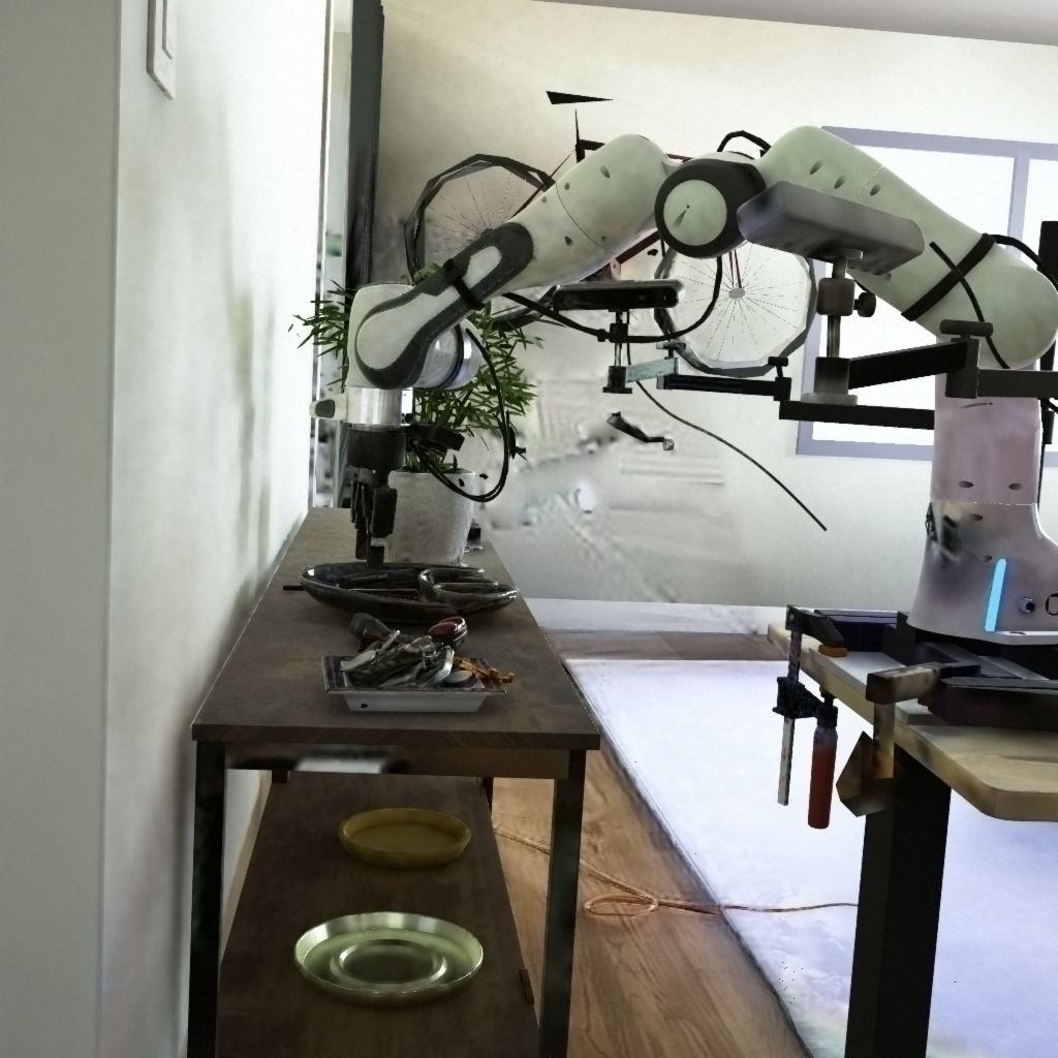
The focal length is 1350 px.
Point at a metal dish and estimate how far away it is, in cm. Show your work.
Pixel: (358, 967)
Edge pixels: (294, 959), (482, 959)
Apparent span = 482 - 294 = 188 px
Physical span: about 20.3 cm
Distance = focal length * physical span / apparent span = 1350 * 20.3 / 188 = 145.8 cm
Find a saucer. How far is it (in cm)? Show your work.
Pixel: (400, 846)
Edge pixels: (338, 837), (470, 837)
Apparent span = 470 - 338 = 132 px
Physical span: about 17.5 cm
Distance = focal length * physical span / apparent span = 1350 * 17.5 / 132 = 179.0 cm
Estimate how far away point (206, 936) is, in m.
1.214
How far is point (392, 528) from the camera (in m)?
1.696
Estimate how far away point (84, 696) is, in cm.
83.4
